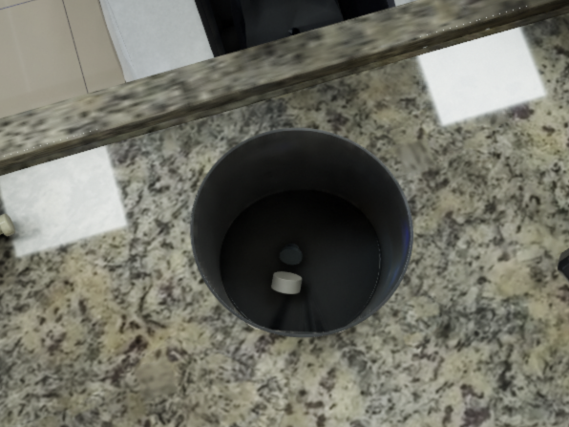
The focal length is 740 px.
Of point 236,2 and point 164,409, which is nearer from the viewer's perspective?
point 164,409

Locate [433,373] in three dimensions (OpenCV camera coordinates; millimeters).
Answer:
(121, 130, 600)

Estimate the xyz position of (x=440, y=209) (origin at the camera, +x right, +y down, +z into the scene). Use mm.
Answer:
(131, -3, 625)

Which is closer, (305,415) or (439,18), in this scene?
(305,415)

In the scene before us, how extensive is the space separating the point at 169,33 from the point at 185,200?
63.9cm

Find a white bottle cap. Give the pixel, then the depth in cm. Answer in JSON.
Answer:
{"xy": [288, 286], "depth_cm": 58.4}

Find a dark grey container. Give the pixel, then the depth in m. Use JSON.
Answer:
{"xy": [318, 209], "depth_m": 0.620}

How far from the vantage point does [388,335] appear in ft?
1.984

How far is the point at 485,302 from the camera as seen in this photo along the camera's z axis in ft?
2.005

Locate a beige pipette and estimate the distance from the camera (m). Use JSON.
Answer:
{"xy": [8, 224], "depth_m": 0.596}

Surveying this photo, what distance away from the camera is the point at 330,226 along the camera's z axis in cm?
61.8

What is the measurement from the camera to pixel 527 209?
2.054ft

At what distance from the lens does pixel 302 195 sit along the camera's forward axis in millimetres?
622

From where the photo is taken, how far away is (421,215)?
624 millimetres

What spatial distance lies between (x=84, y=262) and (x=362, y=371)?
24.4cm

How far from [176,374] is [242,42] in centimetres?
88.8

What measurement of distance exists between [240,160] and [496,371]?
281 mm

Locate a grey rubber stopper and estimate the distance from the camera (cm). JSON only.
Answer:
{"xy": [289, 250], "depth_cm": 59.7}

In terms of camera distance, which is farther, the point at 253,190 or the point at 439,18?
the point at 439,18

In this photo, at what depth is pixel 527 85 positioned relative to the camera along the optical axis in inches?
25.45

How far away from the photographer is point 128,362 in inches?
23.52
